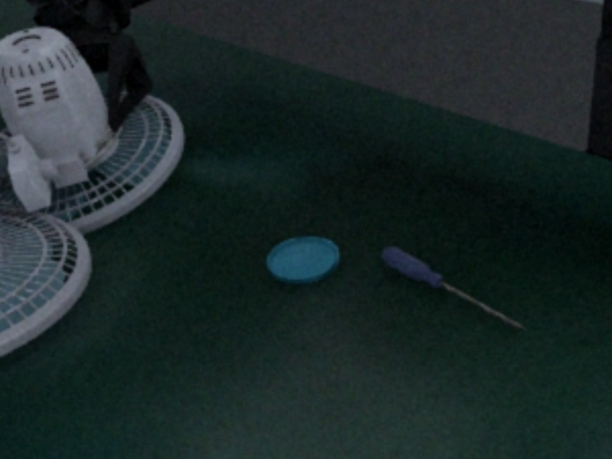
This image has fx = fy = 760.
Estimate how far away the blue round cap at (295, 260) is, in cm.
63.2
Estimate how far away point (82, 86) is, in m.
0.674
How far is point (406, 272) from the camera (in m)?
0.595
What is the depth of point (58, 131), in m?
0.655
